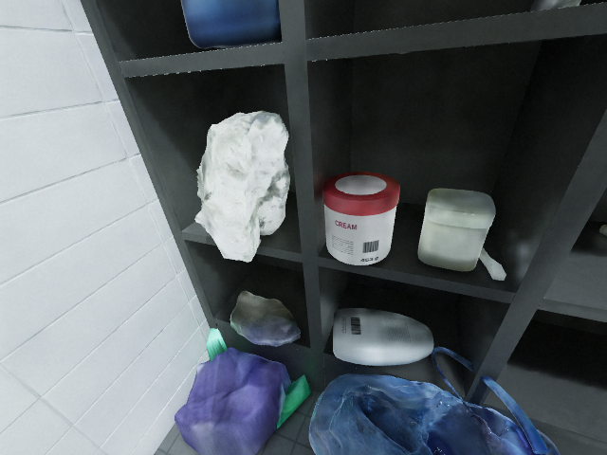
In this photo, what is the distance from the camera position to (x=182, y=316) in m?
0.524

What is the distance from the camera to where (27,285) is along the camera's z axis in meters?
0.294

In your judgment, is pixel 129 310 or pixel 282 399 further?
pixel 282 399

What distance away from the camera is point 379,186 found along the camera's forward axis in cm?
32.1

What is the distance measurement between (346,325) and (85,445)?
423 mm

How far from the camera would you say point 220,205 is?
0.304 metres

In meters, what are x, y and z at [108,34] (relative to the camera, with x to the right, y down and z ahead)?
(-0.232, -0.230, 0.315)

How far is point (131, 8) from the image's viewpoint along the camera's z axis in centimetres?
33.5

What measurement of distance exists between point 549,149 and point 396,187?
148 mm

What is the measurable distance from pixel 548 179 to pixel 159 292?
0.558 m

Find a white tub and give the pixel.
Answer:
(359, 237)

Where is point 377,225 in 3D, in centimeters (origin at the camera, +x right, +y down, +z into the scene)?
(8.8, -0.3, 31.1)

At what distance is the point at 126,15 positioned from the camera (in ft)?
1.085

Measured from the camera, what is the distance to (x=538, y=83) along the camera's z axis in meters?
0.315

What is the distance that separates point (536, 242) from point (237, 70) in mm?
508

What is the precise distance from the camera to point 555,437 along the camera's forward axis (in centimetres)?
38.7

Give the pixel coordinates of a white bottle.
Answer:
[361,336]

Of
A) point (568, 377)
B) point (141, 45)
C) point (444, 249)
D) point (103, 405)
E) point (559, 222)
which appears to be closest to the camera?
point (559, 222)

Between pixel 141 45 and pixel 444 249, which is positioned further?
pixel 141 45
